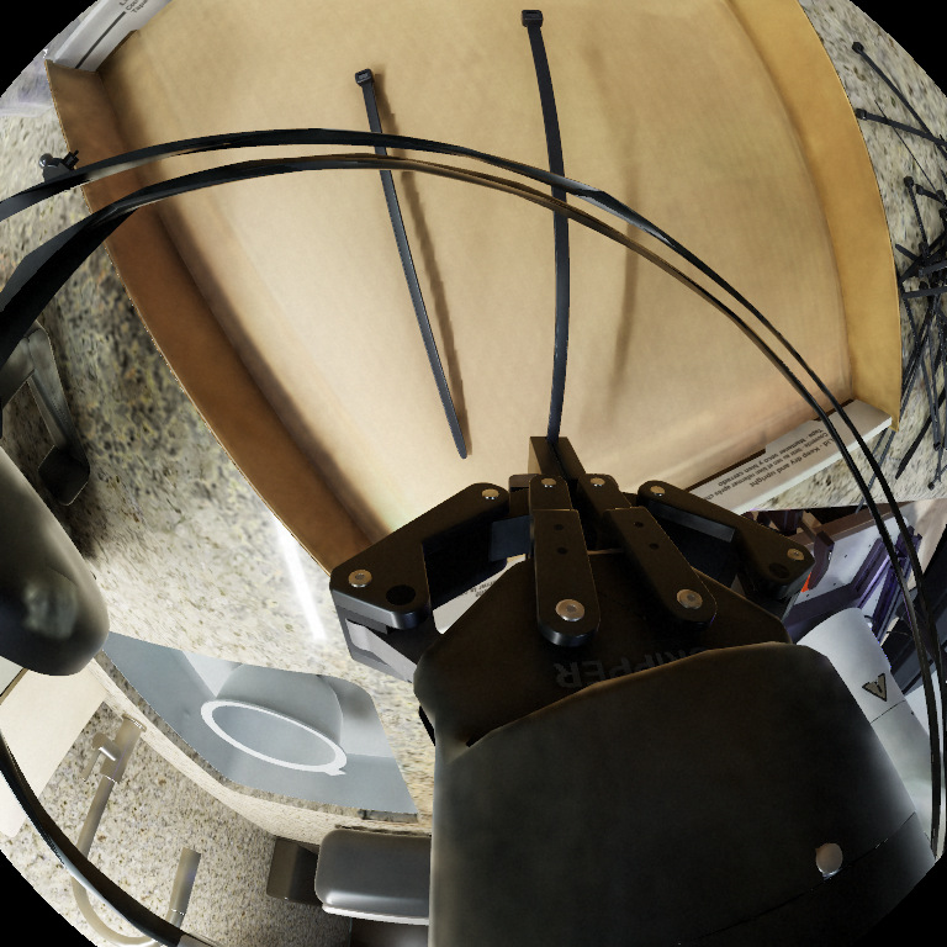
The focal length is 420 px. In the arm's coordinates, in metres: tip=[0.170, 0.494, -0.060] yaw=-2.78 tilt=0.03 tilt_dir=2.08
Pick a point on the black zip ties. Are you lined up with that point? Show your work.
Black zip ties: pixel (903, 466)
Where the gripper would land: (535, 428)
Error right in the picture ≈ 0.311 m
Error up in the picture ≈ -0.017 m
Picture right, in the arm's axes = (cos(yaw), sin(yaw)) = (cos(-2.78), sin(-2.78)) = (-0.935, -0.354)
Picture up, in the arm's axes = (-sin(yaw), cos(yaw)) = (0.354, -0.935)
Move = error right * picture right + error up * picture up = 0.311 * (-0.935, -0.354) + (-0.017) * (0.354, -0.935) = (-0.297, -0.094) m
New position = tip + move = (0.170, 0.494) + (-0.297, -0.094) = (-0.127, 0.400) m
Length of the move = sqrt((-0.297)^2 + (-0.094)^2) = 0.312 m
Lined up (within 0.02 m)? 0.312 >= 0.02, so no
